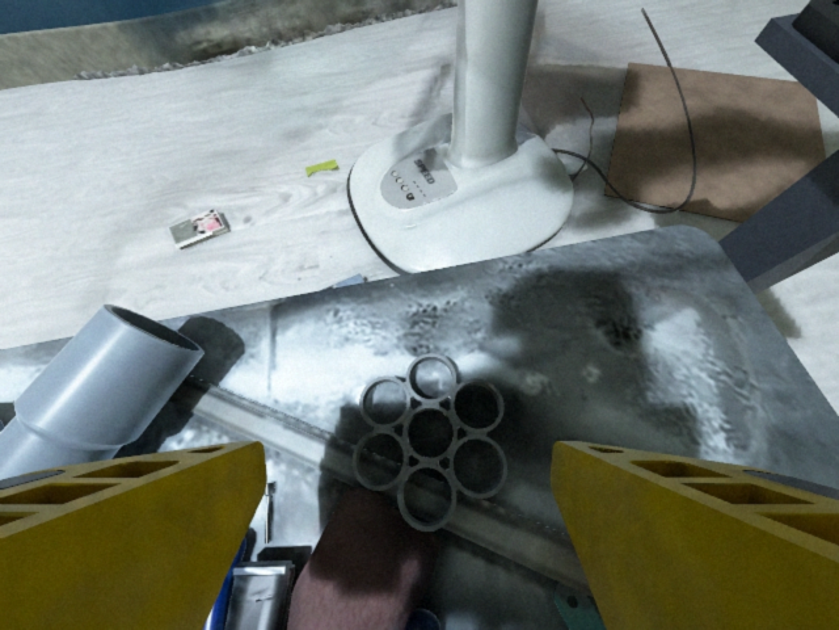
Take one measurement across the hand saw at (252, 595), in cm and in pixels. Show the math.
Actual size ≈ 1.9 cm
Endpoints: (232, 595), (289, 595)
Size in the image = 289 - 232 = 57 px
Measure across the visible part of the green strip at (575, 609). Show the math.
Actual size ≈ 1.1 cm
Endpoints: (562, 617), (591, 601)
Size in the image = sqrt((591 - 562)^2 + (617 - 601)^2) = 33 px
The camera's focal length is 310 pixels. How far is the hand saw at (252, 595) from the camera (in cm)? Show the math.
Distance from the camera = focal length * actual size / size in the image = 310 * 1.9 / 57 = 10.3 cm
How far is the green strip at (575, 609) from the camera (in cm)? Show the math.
Distance from the camera = focal length * actual size / size in the image = 310 * 1.1 / 33 = 10.3 cm
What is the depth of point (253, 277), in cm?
50.5
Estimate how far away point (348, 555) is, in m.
0.112
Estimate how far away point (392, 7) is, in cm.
76.6
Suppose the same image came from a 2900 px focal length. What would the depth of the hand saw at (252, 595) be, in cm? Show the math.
Distance from the camera = focal length * actual size / size in the image = 2900 * 1.9 / 57 = 96.7 cm
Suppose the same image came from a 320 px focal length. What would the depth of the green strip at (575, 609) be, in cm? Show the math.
Distance from the camera = focal length * actual size / size in the image = 320 * 1.1 / 33 = 10.7 cm
